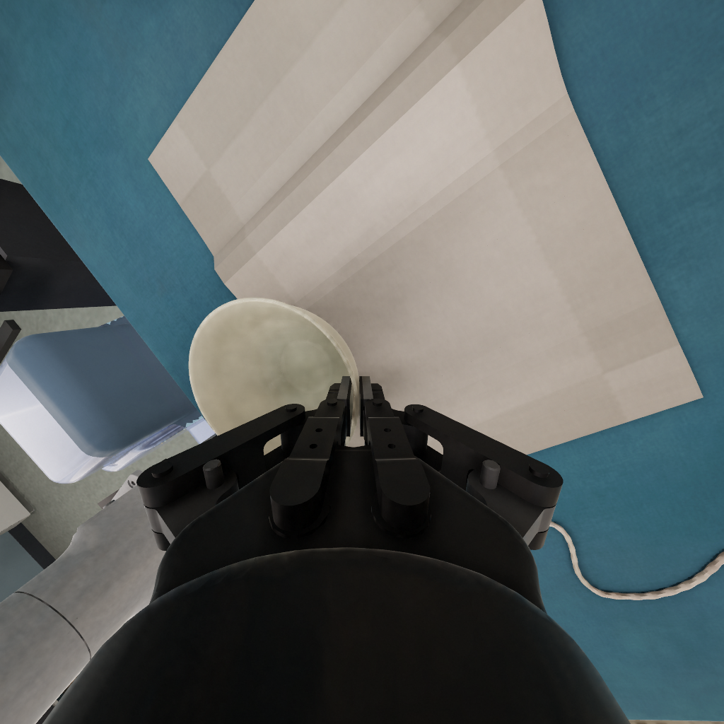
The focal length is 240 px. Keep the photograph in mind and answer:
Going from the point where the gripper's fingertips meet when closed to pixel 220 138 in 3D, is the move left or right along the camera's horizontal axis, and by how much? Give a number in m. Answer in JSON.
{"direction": "left", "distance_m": 0.123}

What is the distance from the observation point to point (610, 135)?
162mm

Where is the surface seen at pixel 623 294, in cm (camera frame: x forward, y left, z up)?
(18.2, -19.8, 5.1)

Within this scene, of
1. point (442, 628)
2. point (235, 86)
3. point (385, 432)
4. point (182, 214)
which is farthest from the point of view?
point (182, 214)

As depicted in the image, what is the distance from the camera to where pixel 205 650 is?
0.02 m

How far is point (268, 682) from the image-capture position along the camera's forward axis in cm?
1.8

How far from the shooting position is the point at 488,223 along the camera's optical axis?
7.46 inches

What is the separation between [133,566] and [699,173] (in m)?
0.64

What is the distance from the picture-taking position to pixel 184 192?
24.0cm

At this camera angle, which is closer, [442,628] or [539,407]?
[442,628]

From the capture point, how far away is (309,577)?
0.95 inches

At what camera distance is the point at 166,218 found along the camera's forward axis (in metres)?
0.26

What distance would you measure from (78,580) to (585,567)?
543 mm

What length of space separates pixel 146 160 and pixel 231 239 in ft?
0.39

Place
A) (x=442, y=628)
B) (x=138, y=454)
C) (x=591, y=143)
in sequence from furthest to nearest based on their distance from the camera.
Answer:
1. (x=138, y=454)
2. (x=591, y=143)
3. (x=442, y=628)

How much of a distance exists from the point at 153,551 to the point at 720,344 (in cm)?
60.8

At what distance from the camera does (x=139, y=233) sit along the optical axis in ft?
0.88

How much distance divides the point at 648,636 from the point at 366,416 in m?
0.44

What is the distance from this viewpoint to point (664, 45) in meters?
0.15

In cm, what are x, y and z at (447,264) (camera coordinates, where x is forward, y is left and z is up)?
(20.4, -7.2, 8.3)

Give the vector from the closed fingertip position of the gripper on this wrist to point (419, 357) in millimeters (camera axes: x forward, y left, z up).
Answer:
(77, -59, 25)

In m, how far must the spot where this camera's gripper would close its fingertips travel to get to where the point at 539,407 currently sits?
0.18

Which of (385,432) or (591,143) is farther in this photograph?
(591,143)

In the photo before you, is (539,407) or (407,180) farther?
(539,407)

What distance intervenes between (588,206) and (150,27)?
0.39 metres

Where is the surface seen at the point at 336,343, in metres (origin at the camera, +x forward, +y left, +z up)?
(0.131, 0.014, 0.010)

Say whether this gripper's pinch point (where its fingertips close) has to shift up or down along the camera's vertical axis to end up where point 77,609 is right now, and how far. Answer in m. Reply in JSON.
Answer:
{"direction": "down", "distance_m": 0.235}
